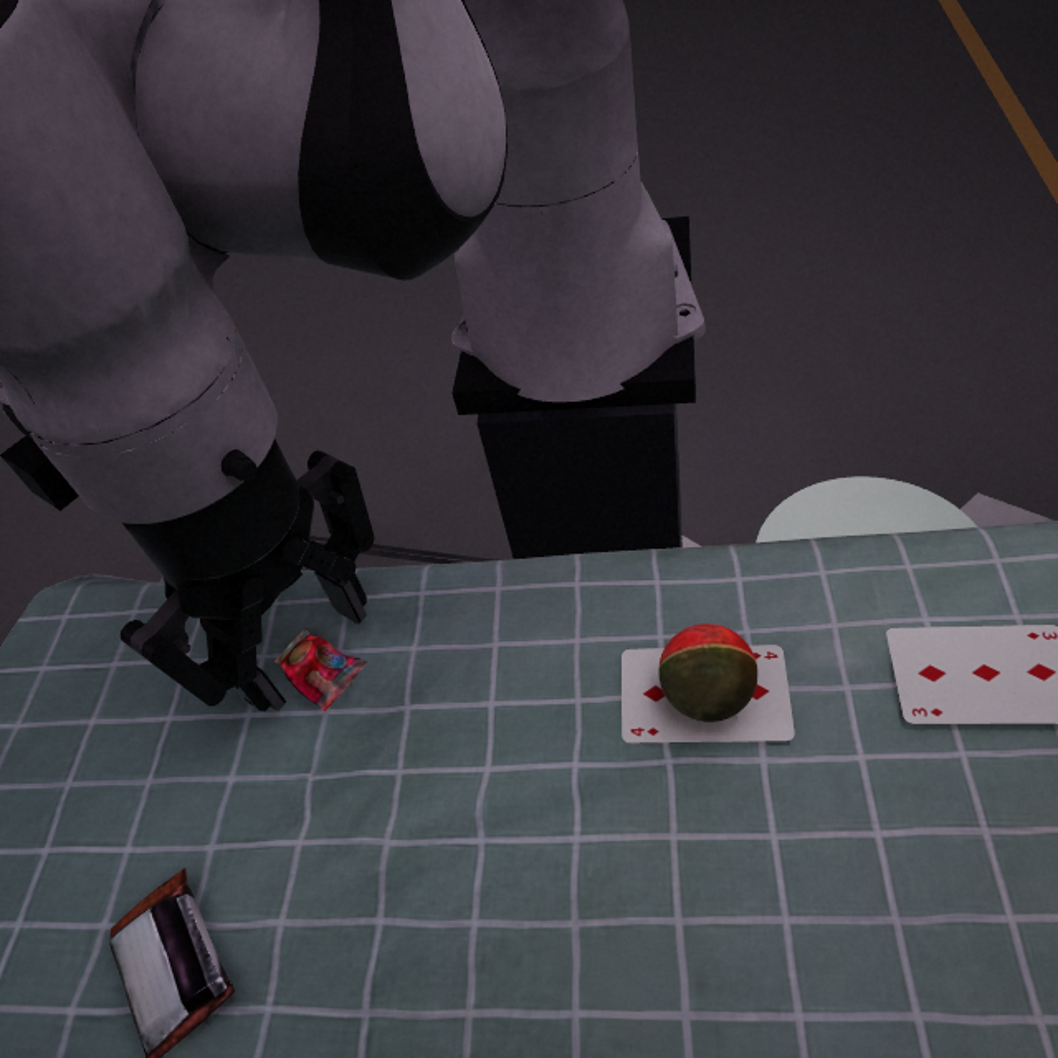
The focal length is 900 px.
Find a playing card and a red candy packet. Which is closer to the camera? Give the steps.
Playing card: pixel (989, 658), depth ≈ 46.2 cm
Red candy packet: pixel (323, 670), depth ≈ 51.7 cm
Compare the depths: 46.2 < 51.7
Answer: playing card
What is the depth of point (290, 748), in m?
0.496
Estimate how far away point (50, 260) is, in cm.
27.5
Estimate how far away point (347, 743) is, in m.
0.492
